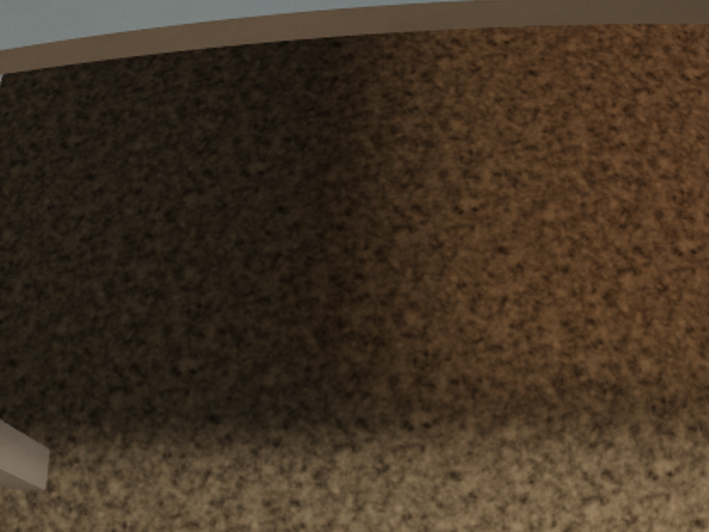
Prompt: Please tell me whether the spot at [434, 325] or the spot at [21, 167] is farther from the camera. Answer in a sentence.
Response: The farther one is the spot at [21, 167].

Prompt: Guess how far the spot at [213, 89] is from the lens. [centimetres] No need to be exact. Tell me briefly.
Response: About 108 centimetres from the camera.

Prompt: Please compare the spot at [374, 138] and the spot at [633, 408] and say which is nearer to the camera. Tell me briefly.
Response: Should be the spot at [633, 408].

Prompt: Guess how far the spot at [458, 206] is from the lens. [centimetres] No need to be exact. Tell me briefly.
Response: 97 centimetres, roughly.

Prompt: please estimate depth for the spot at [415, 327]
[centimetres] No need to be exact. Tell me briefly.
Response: Approximately 91 centimetres.

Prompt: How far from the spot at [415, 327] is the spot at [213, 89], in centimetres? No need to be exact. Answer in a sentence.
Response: The distance is about 44 centimetres.

